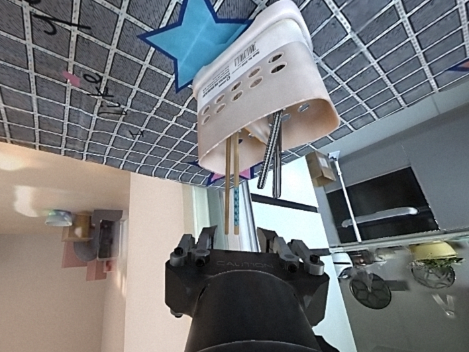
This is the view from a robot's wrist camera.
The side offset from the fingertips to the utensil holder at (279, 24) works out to 43 millimetres to the right.
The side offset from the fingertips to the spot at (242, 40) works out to 4 millimetres to the right.
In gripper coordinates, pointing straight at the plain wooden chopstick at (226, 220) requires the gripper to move down.
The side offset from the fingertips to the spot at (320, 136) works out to 97 millimetres to the right.
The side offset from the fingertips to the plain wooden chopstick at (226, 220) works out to 14 millimetres to the left.
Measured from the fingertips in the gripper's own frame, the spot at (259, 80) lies 32 millimetres to the right, 191 millimetres up and 88 millimetres forward.
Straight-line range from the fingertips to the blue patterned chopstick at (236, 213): 92 millimetres.
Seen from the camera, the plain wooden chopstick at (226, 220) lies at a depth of 330 millimetres.
